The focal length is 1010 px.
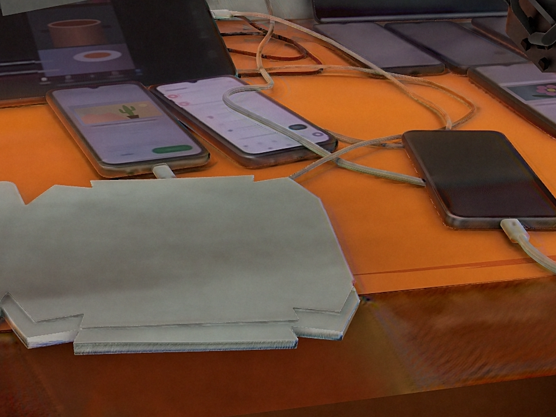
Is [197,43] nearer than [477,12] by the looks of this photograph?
Yes

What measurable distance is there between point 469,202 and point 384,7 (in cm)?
50.2

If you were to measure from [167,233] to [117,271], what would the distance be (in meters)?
0.05

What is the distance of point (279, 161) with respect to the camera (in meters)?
0.72

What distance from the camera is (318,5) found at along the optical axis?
108.1 cm

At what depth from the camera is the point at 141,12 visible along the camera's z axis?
2.945 ft

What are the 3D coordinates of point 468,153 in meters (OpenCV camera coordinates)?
(0.137, -0.040, 0.729)

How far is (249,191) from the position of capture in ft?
2.12

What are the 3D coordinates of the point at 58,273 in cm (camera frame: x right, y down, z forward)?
(-11.7, 3.5, 53.6)

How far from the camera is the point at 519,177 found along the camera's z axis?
0.69 m

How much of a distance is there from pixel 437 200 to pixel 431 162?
63 mm

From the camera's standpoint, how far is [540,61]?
0.33m

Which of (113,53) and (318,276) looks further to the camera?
(113,53)

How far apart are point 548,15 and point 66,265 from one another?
0.31 meters

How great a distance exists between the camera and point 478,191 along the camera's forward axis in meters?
0.66

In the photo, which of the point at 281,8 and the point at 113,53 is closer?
the point at 113,53

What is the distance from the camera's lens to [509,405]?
1.54 m
